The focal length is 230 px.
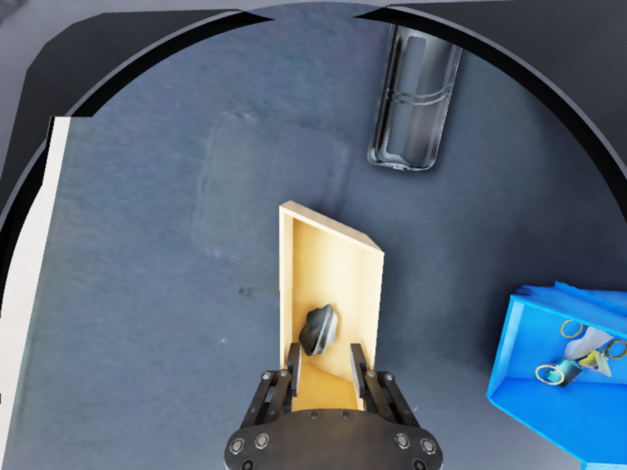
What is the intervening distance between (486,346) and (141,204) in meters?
0.35

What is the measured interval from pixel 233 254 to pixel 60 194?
0.16 m

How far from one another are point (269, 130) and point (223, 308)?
0.17 meters

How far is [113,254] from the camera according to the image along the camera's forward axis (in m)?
0.21

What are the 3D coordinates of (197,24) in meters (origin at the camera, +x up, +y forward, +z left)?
(0.011, 0.013, 0.006)

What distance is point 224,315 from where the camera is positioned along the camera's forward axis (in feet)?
0.74

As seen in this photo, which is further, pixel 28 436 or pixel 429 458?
pixel 28 436

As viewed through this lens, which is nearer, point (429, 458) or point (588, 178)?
point (429, 458)

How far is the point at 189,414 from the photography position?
250 mm

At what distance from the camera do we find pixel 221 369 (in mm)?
238

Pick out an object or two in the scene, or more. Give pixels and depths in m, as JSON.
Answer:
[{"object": "teal binder clip", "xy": [562, 365], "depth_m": 0.221}, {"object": "light grey flat scrap", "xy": [575, 351], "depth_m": 0.220}, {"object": "yellow binder clip", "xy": [601, 360], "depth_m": 0.218}, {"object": "dark crumpled wrapper", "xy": [323, 323], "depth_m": 0.188}]

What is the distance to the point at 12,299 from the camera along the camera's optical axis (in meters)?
1.03

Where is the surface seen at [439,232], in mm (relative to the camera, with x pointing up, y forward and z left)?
(3, 208, -113)

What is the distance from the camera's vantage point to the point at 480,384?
9.42 inches

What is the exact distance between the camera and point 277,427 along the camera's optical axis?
10.6 cm

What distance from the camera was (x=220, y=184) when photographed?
0.20 metres

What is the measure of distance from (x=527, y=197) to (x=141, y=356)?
394 millimetres

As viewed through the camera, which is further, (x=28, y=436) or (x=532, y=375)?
(x=28, y=436)
